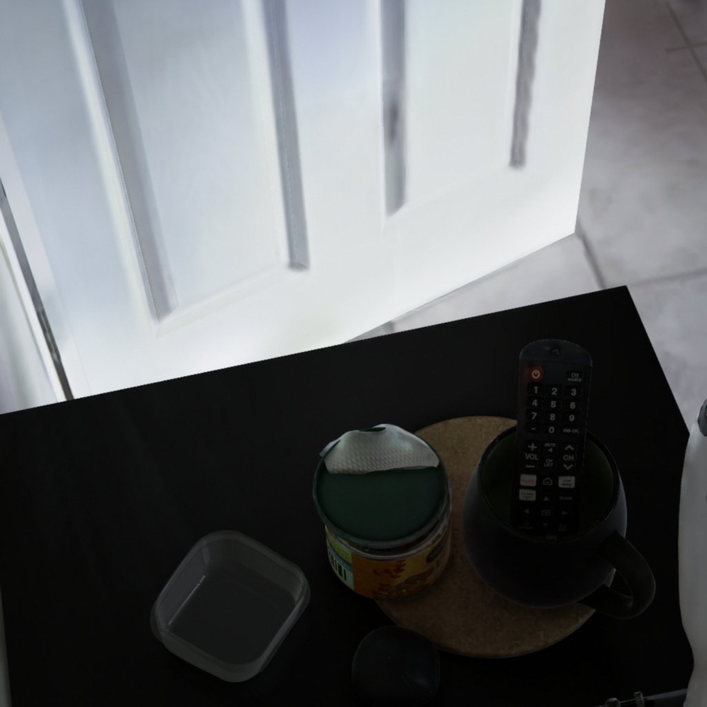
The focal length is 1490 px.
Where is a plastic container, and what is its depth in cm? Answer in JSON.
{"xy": [241, 585], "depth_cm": 101.4}
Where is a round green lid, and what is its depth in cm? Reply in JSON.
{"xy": [416, 501], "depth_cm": 96.5}
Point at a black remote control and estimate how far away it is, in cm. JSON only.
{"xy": [556, 406], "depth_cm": 91.2}
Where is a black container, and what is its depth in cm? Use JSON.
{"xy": [562, 576], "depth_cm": 91.6}
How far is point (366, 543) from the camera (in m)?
0.945
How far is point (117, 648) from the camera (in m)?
0.992
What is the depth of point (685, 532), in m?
0.480
